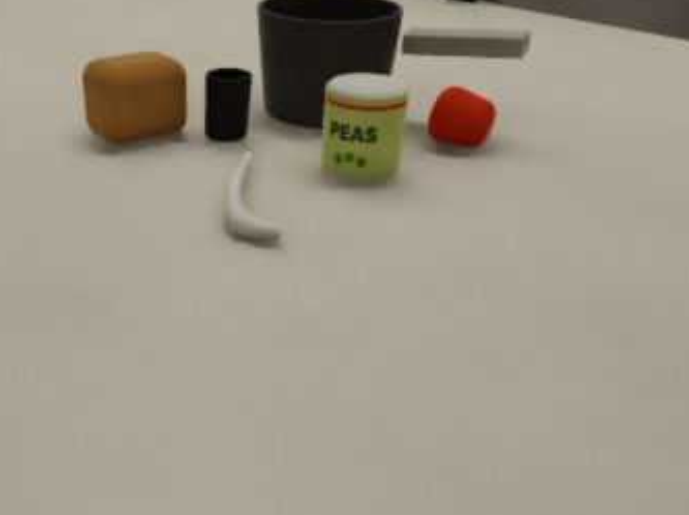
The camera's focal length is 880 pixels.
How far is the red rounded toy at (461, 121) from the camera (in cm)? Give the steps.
Physical size ≈ 3.7 cm
Opposite edges: (432, 106), (487, 134)
Apparent size = √((487 - 432)² + (134 - 106)²) = 62 px
Depth = focal length · physical size / apparent size = 880 · 3.7 / 62 = 52.5 cm
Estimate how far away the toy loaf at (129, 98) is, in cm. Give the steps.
Physical size ≈ 6.3 cm
Opposite edges: (85, 102), (186, 93)
Apparent size = √((186 - 85)² + (102 - 93)²) = 101 px
Depth = focal length · physical size / apparent size = 880 · 6.3 / 101 = 54.9 cm
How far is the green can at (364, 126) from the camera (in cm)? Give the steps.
Physical size ≈ 6.0 cm
Opposite edges: (361, 181), (368, 74)
Apparent size = √((368 - 361)² + (181 - 74)²) = 107 px
Depth = focal length · physical size / apparent size = 880 · 6.0 / 107 = 49.3 cm
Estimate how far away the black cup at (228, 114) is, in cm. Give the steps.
Physical size ≈ 4.8 cm
Opposite edges: (228, 68), (228, 142)
Apparent size = 142 - 68 = 74 px
Depth = focal length · physical size / apparent size = 880 · 4.8 / 74 = 57.1 cm
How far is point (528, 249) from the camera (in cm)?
43.0
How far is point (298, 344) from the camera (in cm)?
35.7
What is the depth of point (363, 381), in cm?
33.5
